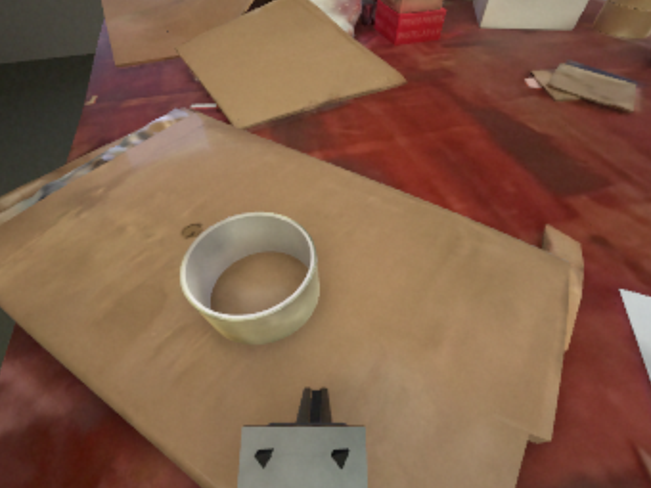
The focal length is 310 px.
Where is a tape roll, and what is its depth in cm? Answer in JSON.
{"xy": [203, 263], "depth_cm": 22.9}
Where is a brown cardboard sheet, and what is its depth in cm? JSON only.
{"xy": [311, 58], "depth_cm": 51.3}
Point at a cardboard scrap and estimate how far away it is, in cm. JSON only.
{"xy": [607, 92], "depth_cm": 48.5}
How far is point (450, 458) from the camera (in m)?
0.19
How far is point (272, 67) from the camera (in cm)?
49.7
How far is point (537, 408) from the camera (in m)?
0.20
